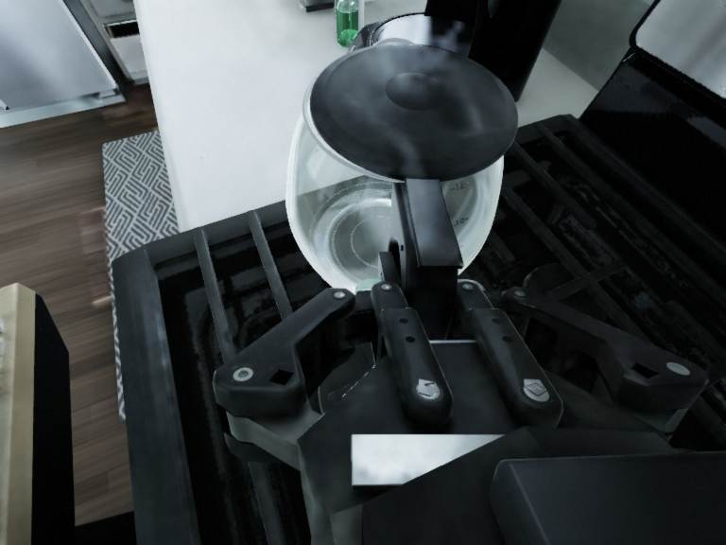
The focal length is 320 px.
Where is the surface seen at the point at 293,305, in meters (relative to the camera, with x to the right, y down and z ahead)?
(-0.068, 0.032, 0.314)

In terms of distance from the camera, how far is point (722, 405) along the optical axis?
0.964 ft

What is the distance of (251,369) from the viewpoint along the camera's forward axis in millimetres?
84

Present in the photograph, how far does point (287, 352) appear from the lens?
9.1 centimetres

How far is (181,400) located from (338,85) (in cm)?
25.8

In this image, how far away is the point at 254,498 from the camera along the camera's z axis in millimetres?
237

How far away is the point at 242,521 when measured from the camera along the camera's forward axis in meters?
0.223

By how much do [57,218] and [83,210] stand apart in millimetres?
110

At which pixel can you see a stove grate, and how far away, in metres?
(156,467), 0.208 metres

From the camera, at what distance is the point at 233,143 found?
0.410 m

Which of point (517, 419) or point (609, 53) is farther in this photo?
point (609, 53)

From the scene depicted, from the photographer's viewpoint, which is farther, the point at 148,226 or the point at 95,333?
the point at 148,226

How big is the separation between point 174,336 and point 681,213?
50.8 centimetres

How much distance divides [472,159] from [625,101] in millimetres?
359

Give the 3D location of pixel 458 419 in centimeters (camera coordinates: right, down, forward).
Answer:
(2.2, 3.4, 7.3)

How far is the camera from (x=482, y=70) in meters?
0.181

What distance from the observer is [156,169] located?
1.617 m
